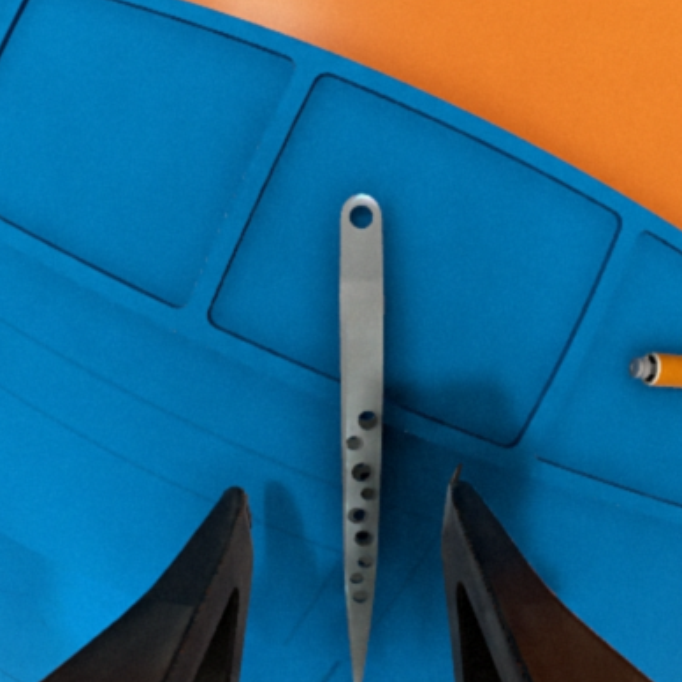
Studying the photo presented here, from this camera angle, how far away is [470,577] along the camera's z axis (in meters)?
0.076

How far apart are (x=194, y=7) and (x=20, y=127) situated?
0.177ft

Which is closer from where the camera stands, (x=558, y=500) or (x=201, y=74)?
(x=201, y=74)

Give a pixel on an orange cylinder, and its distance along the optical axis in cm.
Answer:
(681, 377), 10.9 cm

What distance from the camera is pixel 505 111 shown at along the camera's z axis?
106mm

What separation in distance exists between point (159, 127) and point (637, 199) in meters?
0.117

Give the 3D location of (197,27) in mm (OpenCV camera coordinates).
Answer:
(-33, -71, 99)

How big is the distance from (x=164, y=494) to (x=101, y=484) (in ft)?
0.060

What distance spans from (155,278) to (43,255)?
3.0 centimetres

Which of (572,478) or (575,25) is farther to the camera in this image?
(572,478)

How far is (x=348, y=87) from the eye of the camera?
0.103m

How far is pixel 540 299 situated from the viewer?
113 mm

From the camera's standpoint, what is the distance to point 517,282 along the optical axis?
0.367ft

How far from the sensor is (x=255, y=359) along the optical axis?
11.4 cm

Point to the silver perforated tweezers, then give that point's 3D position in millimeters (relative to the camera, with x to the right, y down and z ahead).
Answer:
(357, 257), at (3, -17, 106)

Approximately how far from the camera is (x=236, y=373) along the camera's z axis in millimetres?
117

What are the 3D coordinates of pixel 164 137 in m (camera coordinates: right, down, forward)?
(-0.040, -0.045, 0.105)

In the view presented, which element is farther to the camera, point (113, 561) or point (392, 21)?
point (113, 561)

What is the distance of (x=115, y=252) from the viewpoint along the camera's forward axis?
0.111 metres
